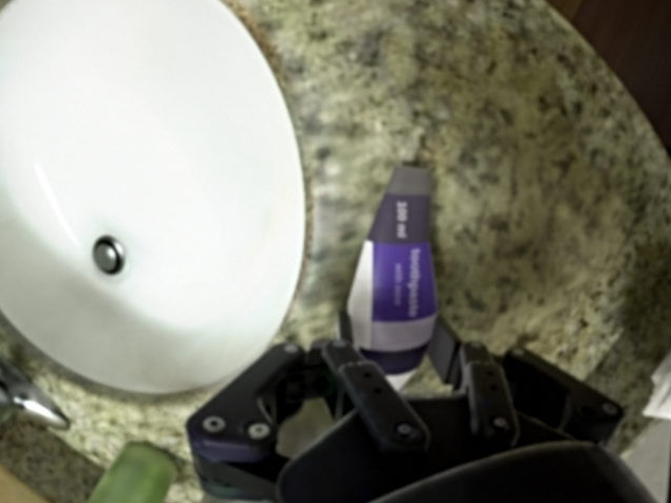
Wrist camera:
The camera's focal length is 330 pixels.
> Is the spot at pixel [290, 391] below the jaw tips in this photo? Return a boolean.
true
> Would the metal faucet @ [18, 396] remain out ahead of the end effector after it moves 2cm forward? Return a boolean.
false
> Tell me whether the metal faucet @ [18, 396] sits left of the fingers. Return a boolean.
true
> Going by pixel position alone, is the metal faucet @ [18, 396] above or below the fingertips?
below
